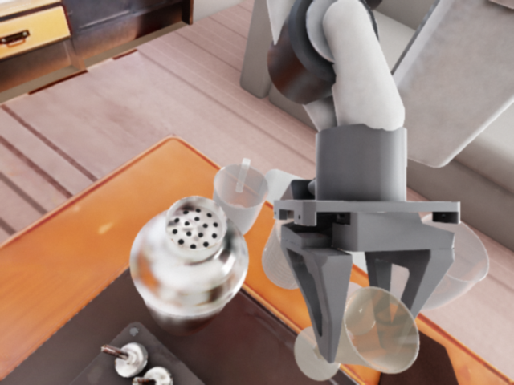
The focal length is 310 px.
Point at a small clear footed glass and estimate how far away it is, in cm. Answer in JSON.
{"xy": [365, 342], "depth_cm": 21.7}
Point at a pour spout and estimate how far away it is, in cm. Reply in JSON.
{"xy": [132, 362], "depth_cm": 26.8}
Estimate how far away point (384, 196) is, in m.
0.18
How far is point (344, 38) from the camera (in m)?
0.16
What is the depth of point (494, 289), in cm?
127.1
